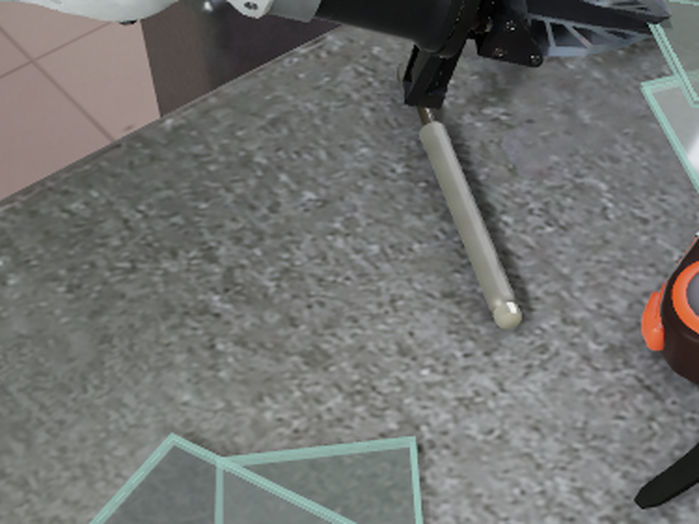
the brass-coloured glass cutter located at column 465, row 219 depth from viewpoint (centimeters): 79.9
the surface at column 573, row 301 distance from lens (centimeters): 77.5
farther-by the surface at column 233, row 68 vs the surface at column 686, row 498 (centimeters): 52.7
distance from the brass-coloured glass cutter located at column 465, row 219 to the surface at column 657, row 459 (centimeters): 15.8
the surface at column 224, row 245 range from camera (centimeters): 81.8
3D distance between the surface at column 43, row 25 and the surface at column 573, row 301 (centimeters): 154.0
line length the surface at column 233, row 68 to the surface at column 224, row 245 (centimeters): 42.8
